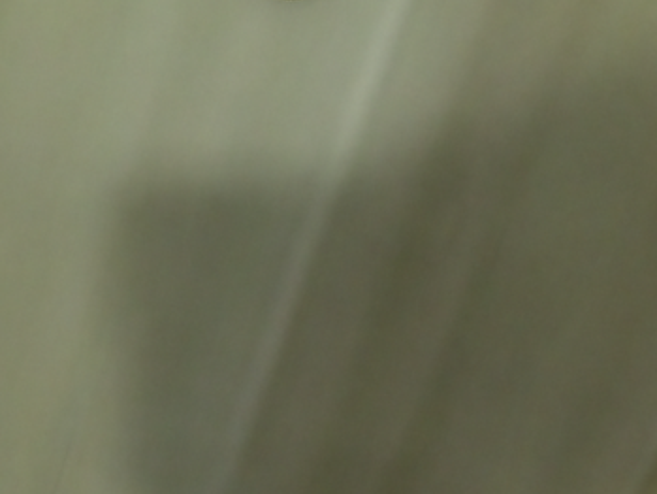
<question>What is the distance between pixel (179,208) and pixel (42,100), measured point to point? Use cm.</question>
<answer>roughly 3.2 centimetres</answer>
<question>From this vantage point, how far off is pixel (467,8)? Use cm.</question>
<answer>19.1 centimetres or so.</answer>
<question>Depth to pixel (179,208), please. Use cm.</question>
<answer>It's about 20.2 centimetres away.</answer>
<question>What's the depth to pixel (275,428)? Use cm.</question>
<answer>The camera is 21.4 centimetres from pixel (275,428).</answer>
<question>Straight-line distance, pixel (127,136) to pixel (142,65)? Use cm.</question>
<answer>Roughly 1.4 centimetres.</answer>
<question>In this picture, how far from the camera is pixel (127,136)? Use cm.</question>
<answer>19.9 centimetres, roughly.</answer>
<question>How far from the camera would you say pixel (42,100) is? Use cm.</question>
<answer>Maybe 19.7 centimetres.</answer>
